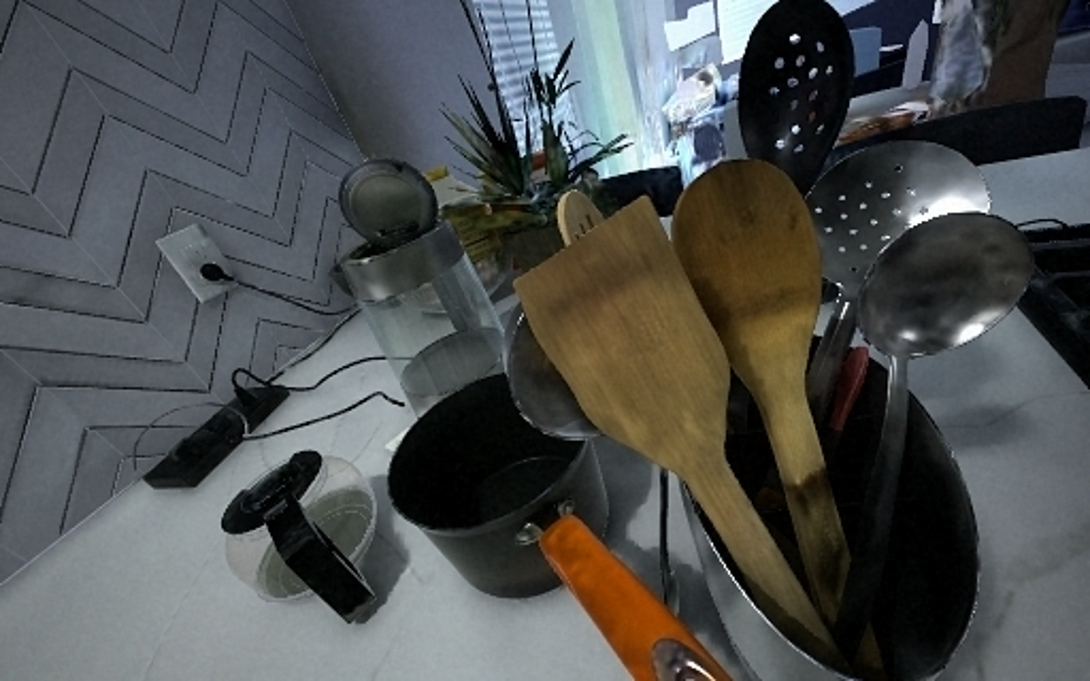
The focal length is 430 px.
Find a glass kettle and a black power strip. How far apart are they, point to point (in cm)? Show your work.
Glass kettle: pixel (405, 296), depth ≈ 44.6 cm
Black power strip: pixel (254, 407), depth ≈ 71.9 cm
Offset across the image ≈ 37.7 cm
Depth offset = 71.9 - 44.6 = 27.3 cm
Distance = sqrt(offset across the image^2 + depth offset^2) = sqrt(37.7^2 + 27.3^2) = 46.5 cm
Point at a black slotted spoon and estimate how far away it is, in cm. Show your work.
Pixel: (797, 22)
Edge pixels: (738, 81), (847, 108)
Size in pixels = sqrt((847 - 738)^2 + (108 - 81)^2) = 112 px
True size ≈ 7.1 cm
Distance = focal length * true size / size in pixels = 430 * 7.1 / 112 = 27.3 cm
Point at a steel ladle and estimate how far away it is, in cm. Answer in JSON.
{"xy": [927, 262], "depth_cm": 19.9}
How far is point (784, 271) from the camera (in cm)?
18.5
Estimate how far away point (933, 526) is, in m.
0.201
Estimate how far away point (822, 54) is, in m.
0.265
